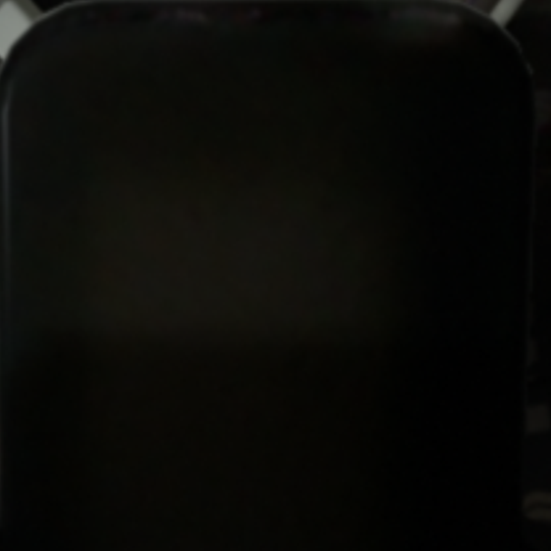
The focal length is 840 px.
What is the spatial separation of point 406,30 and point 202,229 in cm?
2.9

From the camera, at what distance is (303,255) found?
88 millimetres

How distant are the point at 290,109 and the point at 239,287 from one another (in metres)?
0.02

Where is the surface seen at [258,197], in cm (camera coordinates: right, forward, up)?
(-0.2, 8.6, 0.8)

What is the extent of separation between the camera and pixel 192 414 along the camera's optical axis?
91 millimetres

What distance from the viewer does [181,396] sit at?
3.54 inches

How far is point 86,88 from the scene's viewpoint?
8.1 centimetres

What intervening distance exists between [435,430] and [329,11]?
4.5 cm

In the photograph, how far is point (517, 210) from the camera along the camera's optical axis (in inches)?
3.52

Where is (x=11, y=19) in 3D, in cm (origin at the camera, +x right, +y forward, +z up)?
(-4.5, 13.4, 4.3)

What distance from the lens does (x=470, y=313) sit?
91 millimetres

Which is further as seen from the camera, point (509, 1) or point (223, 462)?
point (509, 1)

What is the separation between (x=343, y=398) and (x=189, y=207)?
0.03m

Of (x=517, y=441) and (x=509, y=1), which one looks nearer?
(x=517, y=441)

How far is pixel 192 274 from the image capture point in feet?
0.28

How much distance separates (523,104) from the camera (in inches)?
3.42

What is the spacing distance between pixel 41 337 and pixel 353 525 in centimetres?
3.9

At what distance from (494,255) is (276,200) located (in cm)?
2.3

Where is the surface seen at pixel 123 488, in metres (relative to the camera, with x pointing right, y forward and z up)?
(-0.016, 0.092, -0.022)

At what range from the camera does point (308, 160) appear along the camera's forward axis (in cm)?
8.6
